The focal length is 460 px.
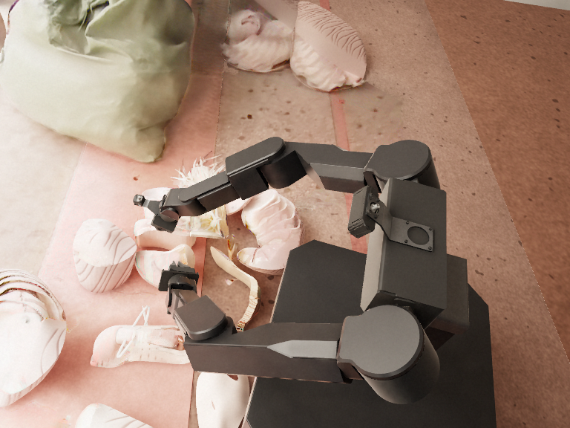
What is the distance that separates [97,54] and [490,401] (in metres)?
1.596

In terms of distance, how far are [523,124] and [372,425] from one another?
6.147 ft

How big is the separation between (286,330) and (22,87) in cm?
145.8

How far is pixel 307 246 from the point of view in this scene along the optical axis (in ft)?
4.491

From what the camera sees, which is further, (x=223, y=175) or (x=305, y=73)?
(x=305, y=73)

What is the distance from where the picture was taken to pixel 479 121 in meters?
2.295

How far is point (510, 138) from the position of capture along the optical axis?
2.251 metres

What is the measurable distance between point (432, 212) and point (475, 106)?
69.68 inches

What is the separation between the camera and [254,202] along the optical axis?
5.381 feet

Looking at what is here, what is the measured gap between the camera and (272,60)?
224.2cm

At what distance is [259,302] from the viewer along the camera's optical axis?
1.433m

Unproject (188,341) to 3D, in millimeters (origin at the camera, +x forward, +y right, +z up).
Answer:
(883, -187, -245)

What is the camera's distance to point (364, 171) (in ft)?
3.187

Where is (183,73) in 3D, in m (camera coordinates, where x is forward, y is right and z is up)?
(1.794, -0.397, 0.548)

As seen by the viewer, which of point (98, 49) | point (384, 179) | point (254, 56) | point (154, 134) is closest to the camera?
point (384, 179)

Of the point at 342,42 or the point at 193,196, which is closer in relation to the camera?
the point at 193,196

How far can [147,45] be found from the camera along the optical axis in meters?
1.595

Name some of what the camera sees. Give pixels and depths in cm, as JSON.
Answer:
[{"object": "pale pink ridged lumps", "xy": [331, 58], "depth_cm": 226.8}, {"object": "grooved rounded block", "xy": [99, 248], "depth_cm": 131.4}, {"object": "cream curved strip", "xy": [215, 253], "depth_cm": 152.9}]
